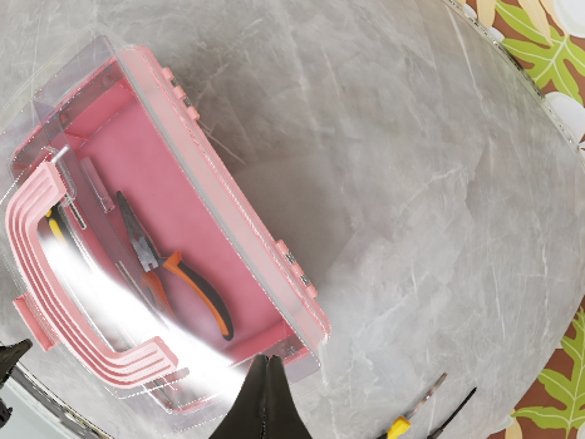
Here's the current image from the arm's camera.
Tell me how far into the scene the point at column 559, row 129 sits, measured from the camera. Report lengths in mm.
Around 281 millimetres.
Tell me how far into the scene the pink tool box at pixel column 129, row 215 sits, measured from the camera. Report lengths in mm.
Around 122 millimetres.
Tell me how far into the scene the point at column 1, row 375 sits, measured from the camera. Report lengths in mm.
Around 136 millimetres.
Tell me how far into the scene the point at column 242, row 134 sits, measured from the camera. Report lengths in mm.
Around 246 millimetres.
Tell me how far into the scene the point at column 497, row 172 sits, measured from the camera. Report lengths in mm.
Around 275 millimetres.
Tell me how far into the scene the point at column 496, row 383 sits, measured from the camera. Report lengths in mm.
Around 313 millimetres.
